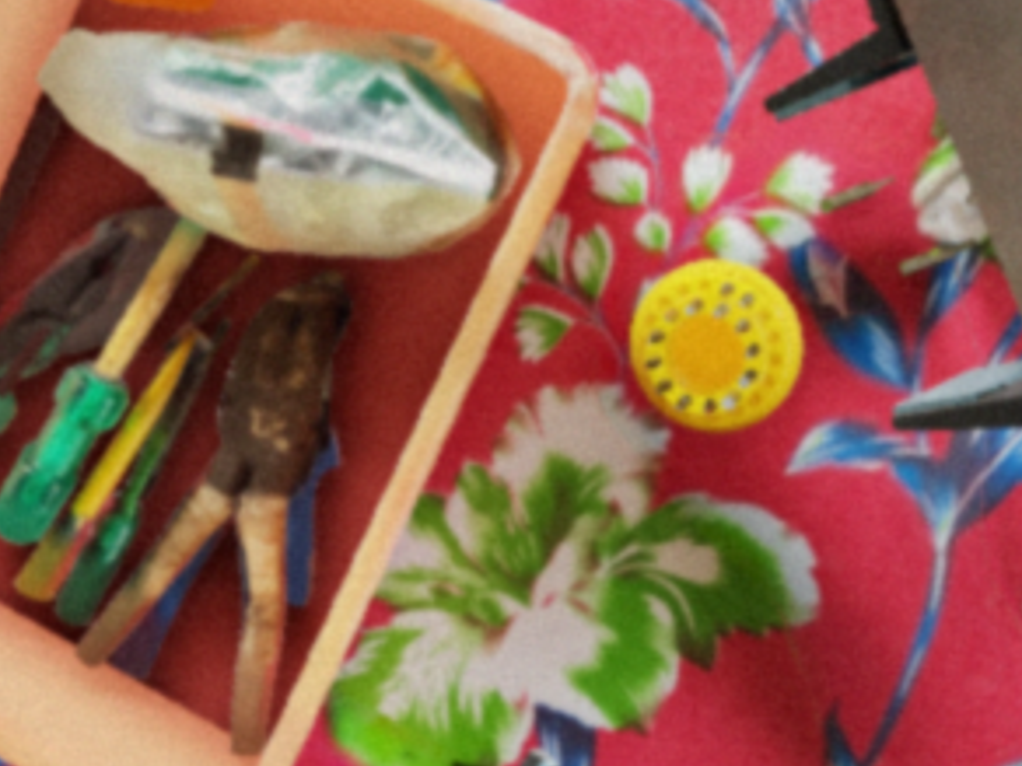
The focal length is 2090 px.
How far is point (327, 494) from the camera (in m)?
0.706
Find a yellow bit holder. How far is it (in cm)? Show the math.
Position in the image: (698, 348)
Endpoints: (655, 283), (776, 405)
Apparent size = √((776 - 655)² + (405 - 283)²) = 172 px
True size ≈ 5.5 cm
Depth = focal length · true size / apparent size = 2090 · 5.5 / 172 = 66.8 cm
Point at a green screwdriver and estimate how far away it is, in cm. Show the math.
Position in the image: (96, 554)
Endpoints: (66, 621), (208, 339)
Apparent size = √((208 - 66)² + (621 - 339)²) = 316 px
True size ≈ 11.2 cm
Depth = focal length · true size / apparent size = 2090 · 11.2 / 316 = 74.1 cm
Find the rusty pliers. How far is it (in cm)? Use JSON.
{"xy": [243, 473], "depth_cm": 69.2}
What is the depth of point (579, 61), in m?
0.610
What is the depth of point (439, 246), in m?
0.666
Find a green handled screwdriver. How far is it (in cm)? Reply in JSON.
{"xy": [40, 498], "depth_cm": 70.7}
